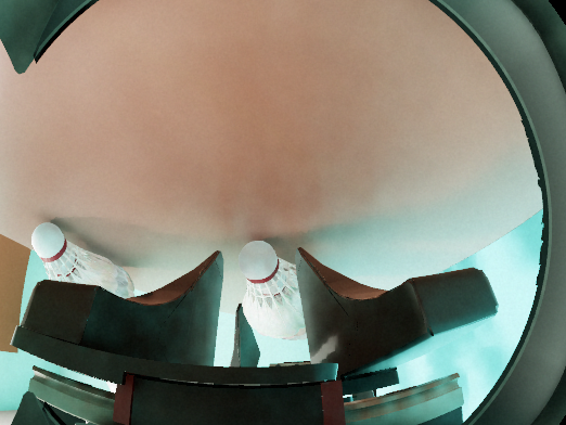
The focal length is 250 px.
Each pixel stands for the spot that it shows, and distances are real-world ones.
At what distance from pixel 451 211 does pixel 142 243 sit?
19.5 centimetres

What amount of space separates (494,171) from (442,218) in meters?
0.051

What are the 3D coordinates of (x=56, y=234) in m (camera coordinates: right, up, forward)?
(-0.137, -0.013, 0.107)

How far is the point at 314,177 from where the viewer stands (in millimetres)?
91

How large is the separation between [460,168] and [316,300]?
8.3cm

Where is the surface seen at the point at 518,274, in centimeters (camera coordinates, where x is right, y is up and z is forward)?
(22.4, -5.5, 15.7)

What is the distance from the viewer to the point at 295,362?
0.235 m

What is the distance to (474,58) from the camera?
42 millimetres

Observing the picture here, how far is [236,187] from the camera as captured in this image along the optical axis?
94 mm

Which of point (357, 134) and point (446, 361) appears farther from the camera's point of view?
point (446, 361)

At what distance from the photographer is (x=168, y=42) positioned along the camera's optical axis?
1.58 inches

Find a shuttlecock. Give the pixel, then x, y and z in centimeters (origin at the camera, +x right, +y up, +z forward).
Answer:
(274, 324), at (-0.5, -7.7, 16.0)

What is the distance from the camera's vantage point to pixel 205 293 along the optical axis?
0.338ft

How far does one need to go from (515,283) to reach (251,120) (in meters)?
0.267

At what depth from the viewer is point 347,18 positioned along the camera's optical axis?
3.9 cm

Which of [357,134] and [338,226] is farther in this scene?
[338,226]

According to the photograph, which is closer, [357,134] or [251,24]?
[251,24]

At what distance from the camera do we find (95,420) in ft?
0.071
